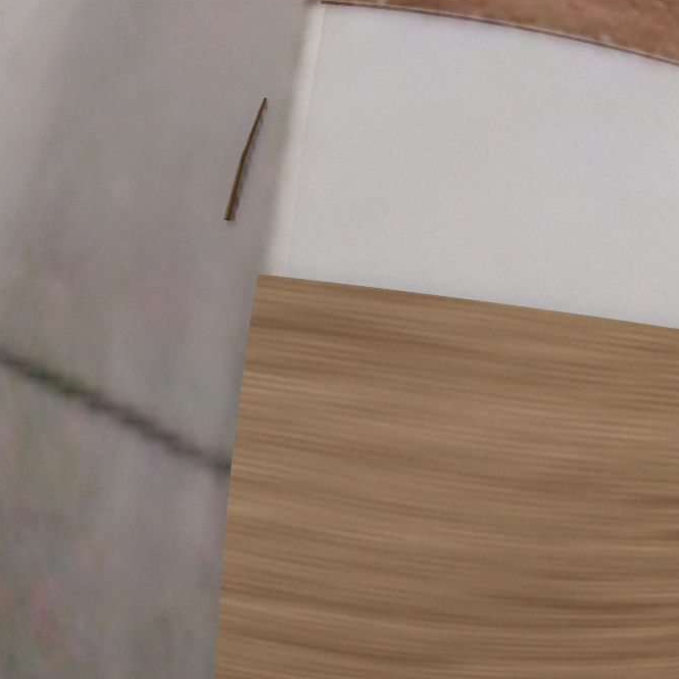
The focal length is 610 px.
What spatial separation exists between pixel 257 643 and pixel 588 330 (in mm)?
135

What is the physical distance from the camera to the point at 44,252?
0.599 feet

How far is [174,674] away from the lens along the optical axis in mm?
160

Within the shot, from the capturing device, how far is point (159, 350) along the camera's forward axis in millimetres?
177

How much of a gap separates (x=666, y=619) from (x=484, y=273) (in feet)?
0.409

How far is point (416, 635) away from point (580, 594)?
5.0 cm

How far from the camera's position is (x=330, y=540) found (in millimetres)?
164

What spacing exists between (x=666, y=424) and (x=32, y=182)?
222 millimetres

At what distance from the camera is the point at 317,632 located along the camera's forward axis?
16.0 centimetres

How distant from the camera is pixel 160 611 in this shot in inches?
6.43

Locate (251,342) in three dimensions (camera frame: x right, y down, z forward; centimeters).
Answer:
(-2.5, 0.1, 17.4)

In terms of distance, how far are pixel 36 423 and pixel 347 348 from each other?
0.100 metres

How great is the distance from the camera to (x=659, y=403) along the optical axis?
17.0 cm

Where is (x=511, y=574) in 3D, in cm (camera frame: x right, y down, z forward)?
(4.8, 6.8, 16.2)

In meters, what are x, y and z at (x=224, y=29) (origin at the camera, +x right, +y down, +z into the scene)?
(-0.043, -0.110, 0.197)

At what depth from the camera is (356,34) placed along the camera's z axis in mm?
196

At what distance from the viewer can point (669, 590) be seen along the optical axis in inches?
6.29

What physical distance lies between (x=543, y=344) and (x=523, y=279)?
0.021 meters
